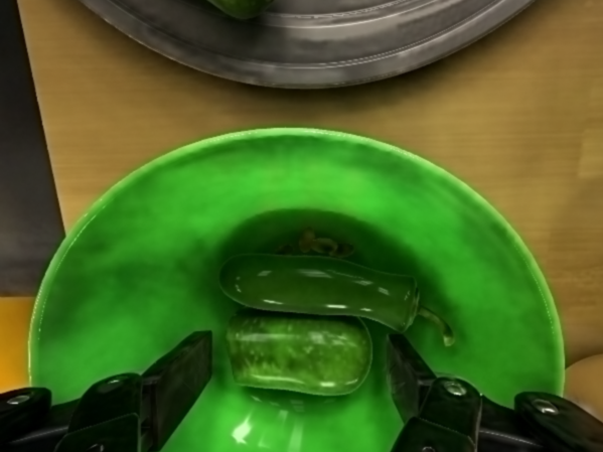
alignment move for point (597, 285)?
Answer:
0.164 m right, then 0.022 m up
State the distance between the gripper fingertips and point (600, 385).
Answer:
0.154 m
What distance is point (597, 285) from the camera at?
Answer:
0.144 m
